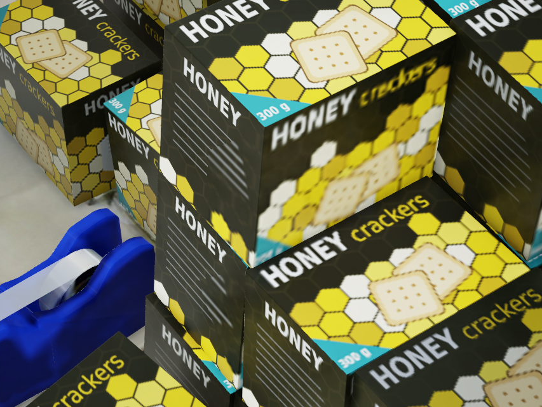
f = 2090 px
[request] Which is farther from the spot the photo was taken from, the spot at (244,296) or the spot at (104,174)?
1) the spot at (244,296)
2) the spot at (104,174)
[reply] 2)
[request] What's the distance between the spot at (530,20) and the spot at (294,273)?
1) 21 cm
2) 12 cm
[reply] 1)
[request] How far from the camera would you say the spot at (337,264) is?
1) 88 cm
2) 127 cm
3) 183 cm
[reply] 2)
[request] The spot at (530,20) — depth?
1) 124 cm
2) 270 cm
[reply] 1)
